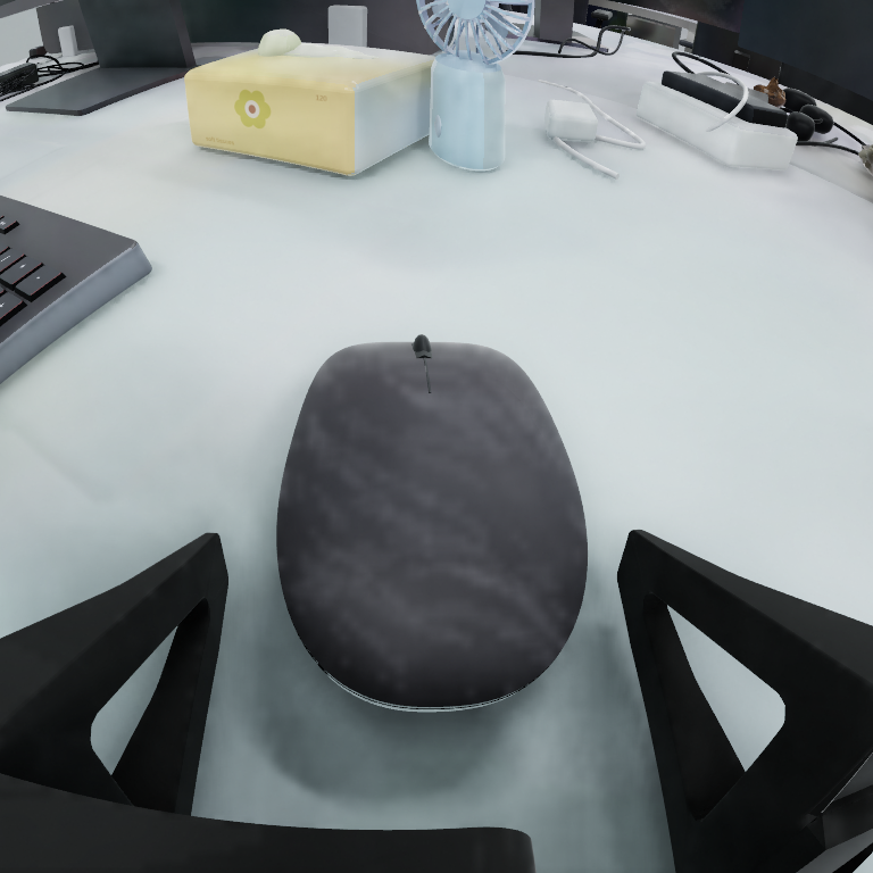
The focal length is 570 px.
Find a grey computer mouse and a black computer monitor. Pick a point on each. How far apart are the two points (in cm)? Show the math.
Grey computer mouse: pixel (459, 556), depth ≈ 9.9 cm
Black computer monitor: pixel (149, 46), depth ≈ 48.6 cm
Gap across the image ≈ 52.4 cm
Depth gap = 48.6 - 9.9 = 38.7 cm
Total distance = √(gap across the image² + depth gap²) = √(52.4² + 38.7²) = 65.1 cm
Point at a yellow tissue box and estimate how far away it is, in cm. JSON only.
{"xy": [387, 99], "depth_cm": 26.6}
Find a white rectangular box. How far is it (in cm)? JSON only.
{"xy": [762, 141], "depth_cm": 32.0}
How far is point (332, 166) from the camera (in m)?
0.276
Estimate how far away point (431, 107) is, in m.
0.288
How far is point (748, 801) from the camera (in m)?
0.063
